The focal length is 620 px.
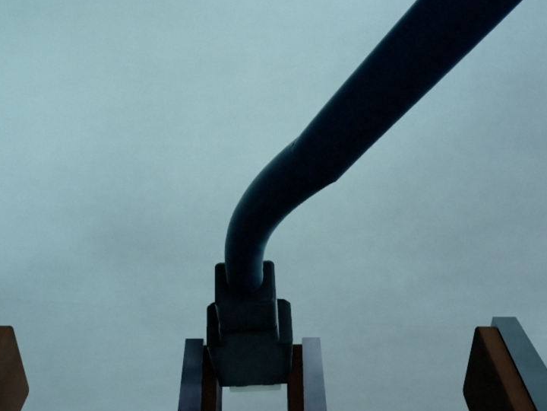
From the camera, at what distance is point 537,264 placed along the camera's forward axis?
0.311 m

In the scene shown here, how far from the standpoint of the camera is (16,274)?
31.5cm

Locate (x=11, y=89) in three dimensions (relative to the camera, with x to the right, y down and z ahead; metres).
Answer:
(-0.106, -0.047, 0.251)

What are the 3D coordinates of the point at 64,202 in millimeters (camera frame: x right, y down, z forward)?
(-97, -1, 287)

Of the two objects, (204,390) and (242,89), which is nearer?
(204,390)

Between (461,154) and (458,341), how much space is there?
0.126 metres

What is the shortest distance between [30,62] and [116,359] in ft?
0.604

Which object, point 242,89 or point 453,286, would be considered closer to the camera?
point 242,89

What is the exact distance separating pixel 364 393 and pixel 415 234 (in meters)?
0.128

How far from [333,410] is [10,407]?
1.034 ft

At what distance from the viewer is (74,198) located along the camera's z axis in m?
0.285

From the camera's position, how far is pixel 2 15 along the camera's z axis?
0.232 meters

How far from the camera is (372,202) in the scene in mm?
286

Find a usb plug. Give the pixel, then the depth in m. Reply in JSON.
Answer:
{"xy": [235, 325], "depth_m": 0.103}

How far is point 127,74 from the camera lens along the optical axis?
24.7 centimetres

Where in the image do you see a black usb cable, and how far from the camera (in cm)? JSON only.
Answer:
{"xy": [286, 179], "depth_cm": 6.3}

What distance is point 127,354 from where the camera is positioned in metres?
0.354

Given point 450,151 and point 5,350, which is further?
point 450,151

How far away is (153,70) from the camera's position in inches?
9.67
